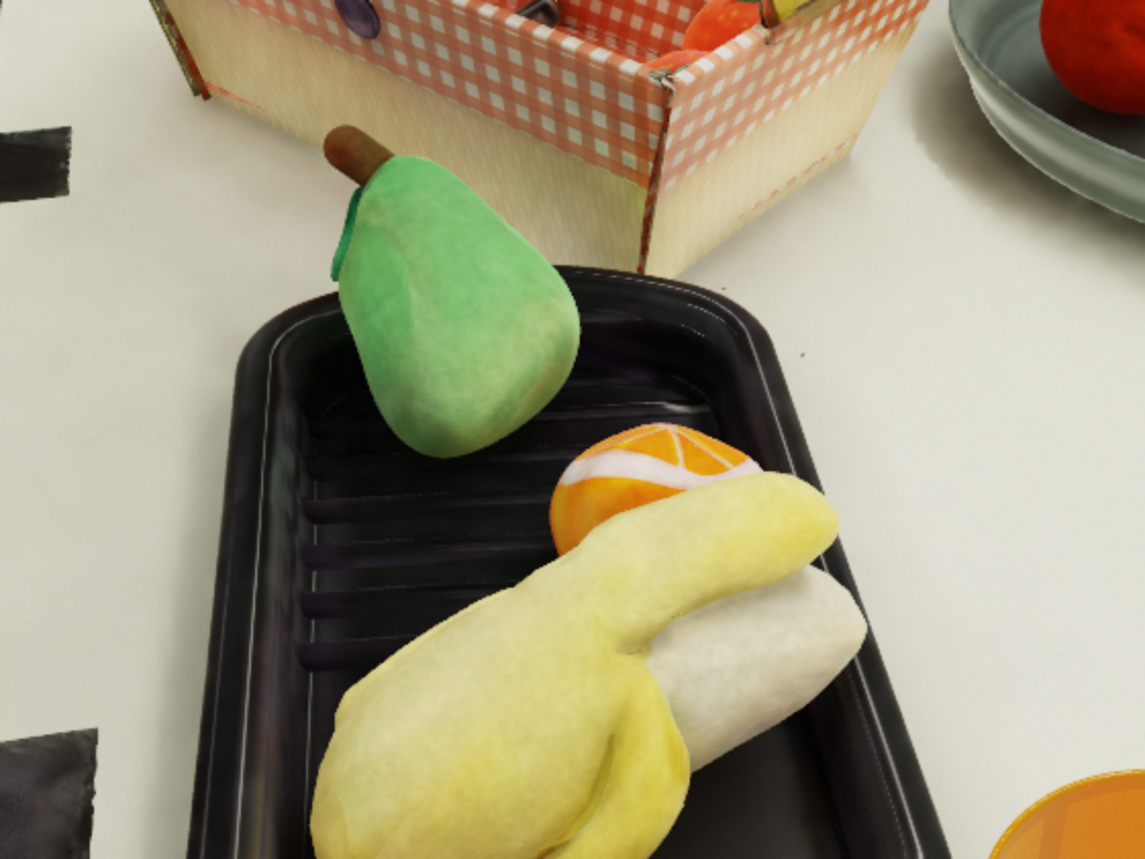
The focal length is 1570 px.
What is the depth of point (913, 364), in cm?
49.7
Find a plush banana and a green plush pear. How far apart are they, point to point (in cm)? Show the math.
Plush banana: at (588, 768), depth: about 31.9 cm
Green plush pear: at (421, 233), depth: about 41.1 cm
Offset in the image plane: about 12.1 cm
Depth offset = 41.1 - 31.9 = 9.2 cm
Distance = sqrt(offset in the image plane^2 + depth offset^2) = sqrt(12.1^2 + 9.2^2) = 15.2 cm
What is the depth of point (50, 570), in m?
0.41
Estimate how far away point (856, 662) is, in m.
0.36
